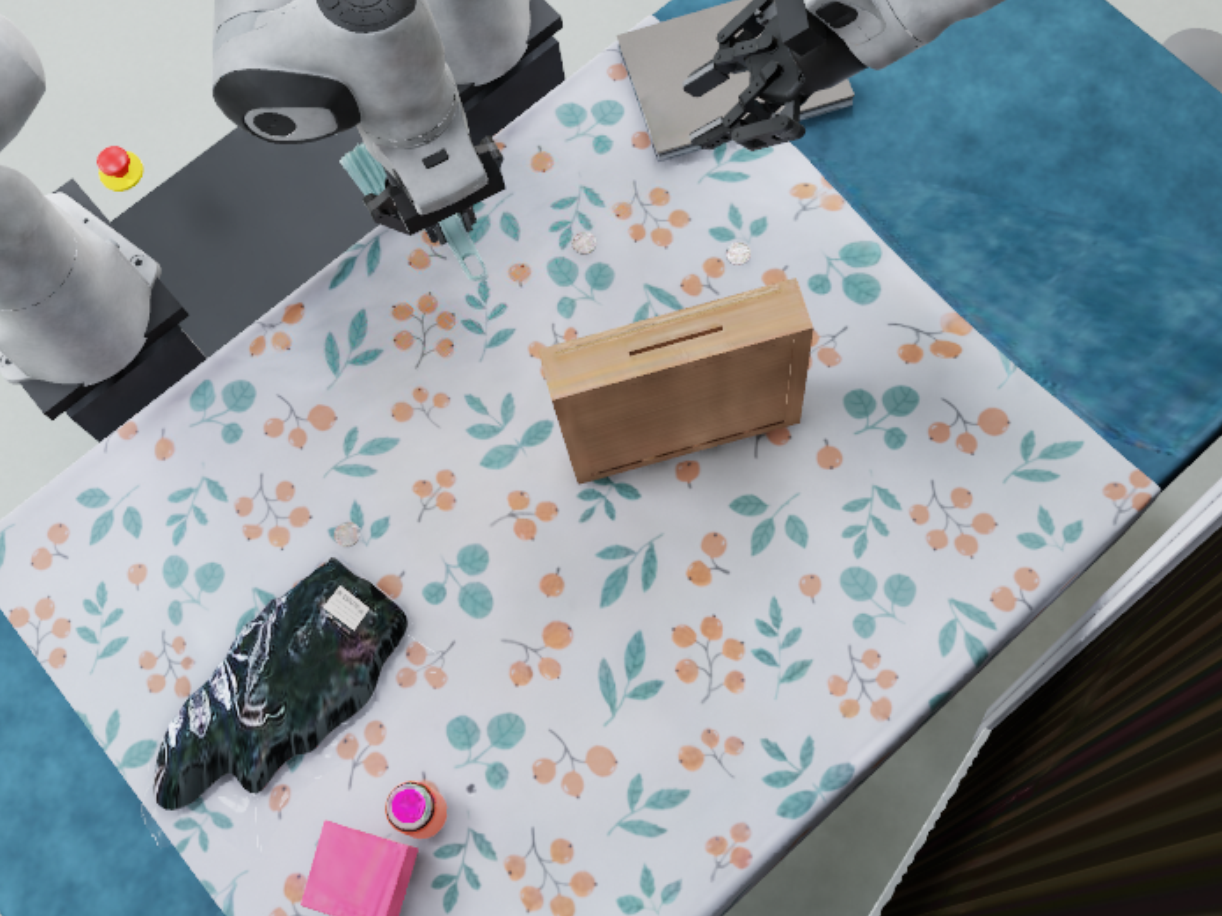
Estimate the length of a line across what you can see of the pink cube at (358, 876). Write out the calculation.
True size ≈ 8.4 cm
Opposite edges: (313, 863), (405, 891)
Size in the image = √((405 - 313)² + (891 - 863)²) = 96 px
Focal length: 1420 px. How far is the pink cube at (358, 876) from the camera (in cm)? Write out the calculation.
Depth = focal length · true size / size in the image = 1420 · 8.4 / 96 = 124.2 cm
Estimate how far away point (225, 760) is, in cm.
128.1
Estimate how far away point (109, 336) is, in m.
1.384
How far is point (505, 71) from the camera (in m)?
1.497
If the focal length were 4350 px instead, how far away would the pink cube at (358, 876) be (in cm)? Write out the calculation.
Depth = focal length · true size / size in the image = 4350 · 8.4 / 96 = 380.6 cm
